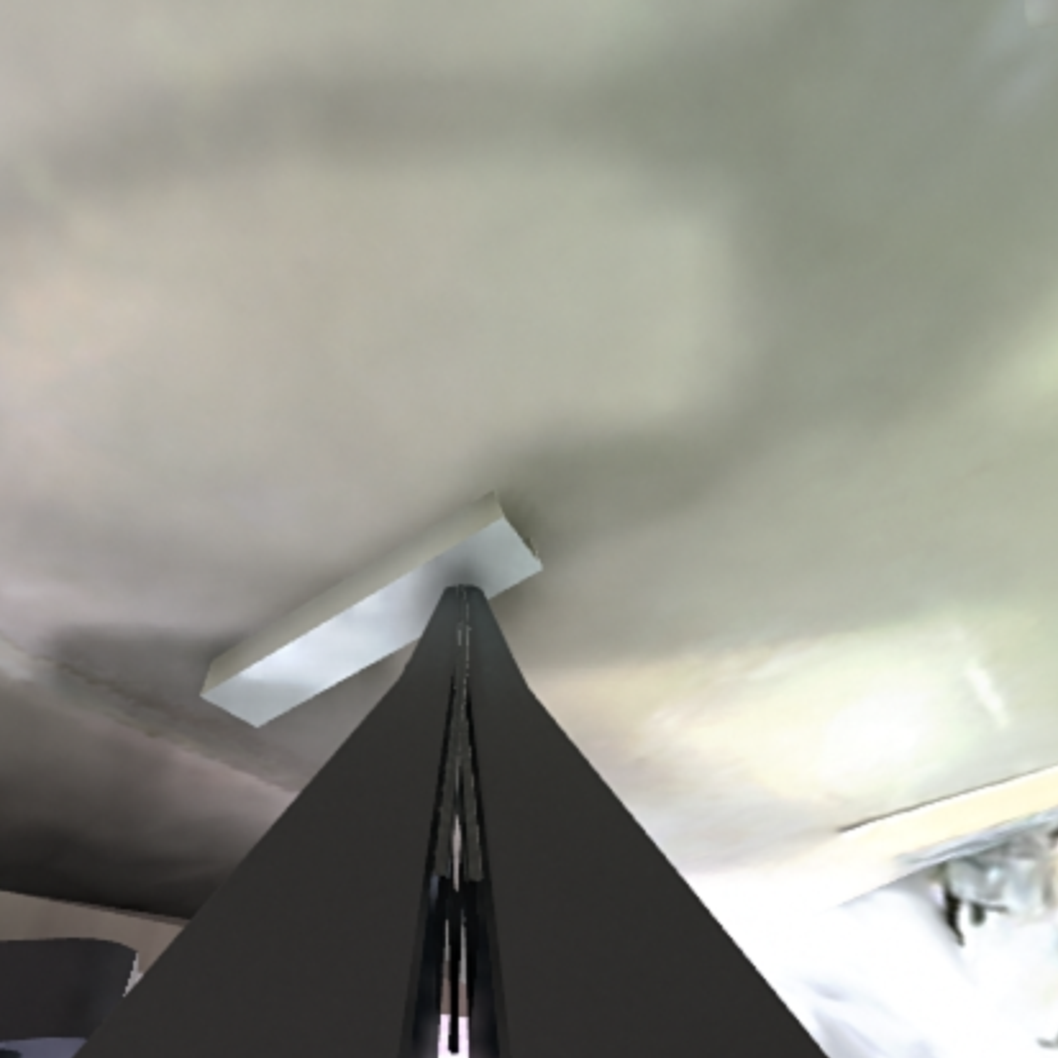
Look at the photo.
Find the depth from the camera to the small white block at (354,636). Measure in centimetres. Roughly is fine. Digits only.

10

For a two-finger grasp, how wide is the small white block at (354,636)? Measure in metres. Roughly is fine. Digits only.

0.02

